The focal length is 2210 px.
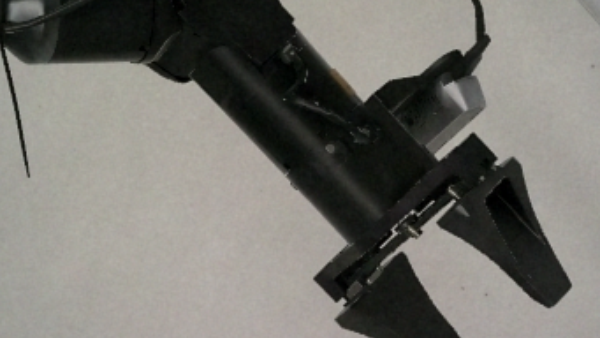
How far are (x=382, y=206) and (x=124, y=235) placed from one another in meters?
0.384

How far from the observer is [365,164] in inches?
43.08

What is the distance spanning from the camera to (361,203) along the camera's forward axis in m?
1.095

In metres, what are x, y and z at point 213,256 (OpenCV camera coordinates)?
(-0.056, 0.056, 1.430)

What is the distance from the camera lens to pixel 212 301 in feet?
4.630

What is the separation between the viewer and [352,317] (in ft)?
3.747

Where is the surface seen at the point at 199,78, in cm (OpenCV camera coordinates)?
(-5.0, -4.6, 111.6)

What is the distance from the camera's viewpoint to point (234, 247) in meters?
1.432

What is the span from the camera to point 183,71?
1.128 m

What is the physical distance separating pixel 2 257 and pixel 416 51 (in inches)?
12.25

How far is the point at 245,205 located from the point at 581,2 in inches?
10.97

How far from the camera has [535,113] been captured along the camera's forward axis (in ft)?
4.825

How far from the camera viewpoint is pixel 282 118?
1096 millimetres

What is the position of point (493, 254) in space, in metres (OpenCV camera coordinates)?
(0.094, 0.042, 1.073)

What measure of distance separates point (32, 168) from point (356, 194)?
435 mm

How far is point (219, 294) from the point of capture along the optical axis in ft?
4.638
